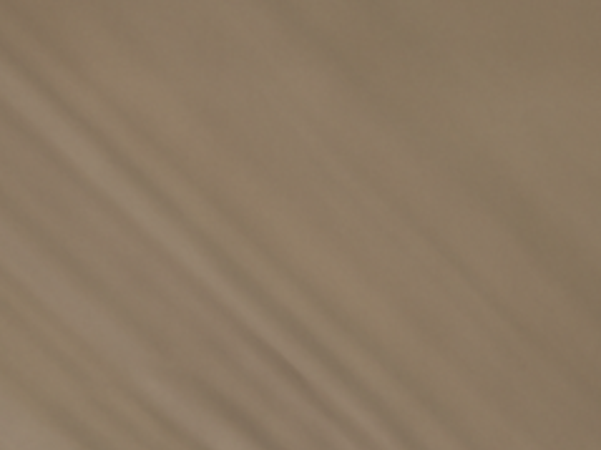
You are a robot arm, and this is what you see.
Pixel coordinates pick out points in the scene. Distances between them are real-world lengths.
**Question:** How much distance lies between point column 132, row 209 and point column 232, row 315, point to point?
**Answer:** 0.7 inches.

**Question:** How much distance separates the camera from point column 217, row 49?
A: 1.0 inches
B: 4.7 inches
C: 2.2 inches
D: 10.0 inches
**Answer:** B

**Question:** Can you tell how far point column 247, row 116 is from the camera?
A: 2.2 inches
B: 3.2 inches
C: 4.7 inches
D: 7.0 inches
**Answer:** C

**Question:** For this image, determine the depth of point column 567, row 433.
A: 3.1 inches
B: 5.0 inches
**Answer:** B

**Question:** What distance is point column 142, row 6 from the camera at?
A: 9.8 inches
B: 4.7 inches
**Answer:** B

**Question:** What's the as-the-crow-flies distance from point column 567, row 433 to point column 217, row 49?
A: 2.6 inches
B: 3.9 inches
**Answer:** A

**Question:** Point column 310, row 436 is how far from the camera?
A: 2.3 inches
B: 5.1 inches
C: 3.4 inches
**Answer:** B

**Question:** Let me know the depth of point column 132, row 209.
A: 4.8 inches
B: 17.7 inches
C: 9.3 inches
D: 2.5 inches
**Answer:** A

